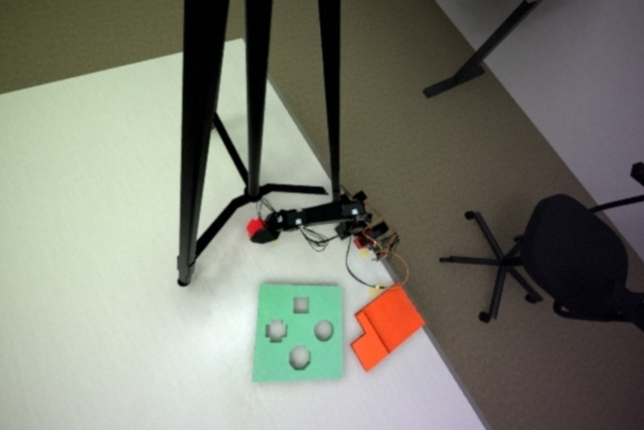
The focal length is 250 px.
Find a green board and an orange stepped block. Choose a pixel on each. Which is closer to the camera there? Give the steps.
Green board: at (263, 365), depth ≈ 47.3 cm
Orange stepped block: at (384, 325), depth ≈ 55.3 cm
Depths: 47.3 < 55.3
Answer: green board
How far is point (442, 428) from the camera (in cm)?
53.1
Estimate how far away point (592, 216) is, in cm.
116.9
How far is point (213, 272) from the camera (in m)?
0.521
